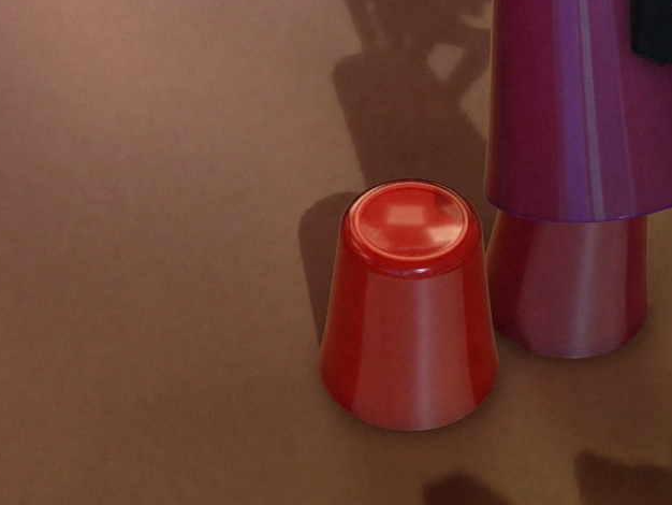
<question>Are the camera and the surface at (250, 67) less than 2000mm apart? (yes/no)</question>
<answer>Yes.</answer>
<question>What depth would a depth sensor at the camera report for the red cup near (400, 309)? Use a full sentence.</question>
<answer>The camera's distance to the red cup near (400, 309) comes out to 487mm.</answer>
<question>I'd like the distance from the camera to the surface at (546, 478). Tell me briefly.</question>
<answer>The camera depth at the surface at (546, 478) is 508mm.</answer>
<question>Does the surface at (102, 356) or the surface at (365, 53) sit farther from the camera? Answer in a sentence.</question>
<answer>Depth comparison of the surface at (102, 356) and the surface at (365, 53): the farther is the surface at (365, 53).</answer>
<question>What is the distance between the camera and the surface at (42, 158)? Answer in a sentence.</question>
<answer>As far as I can tell, the surface at (42, 158) is 655mm from the camera.</answer>
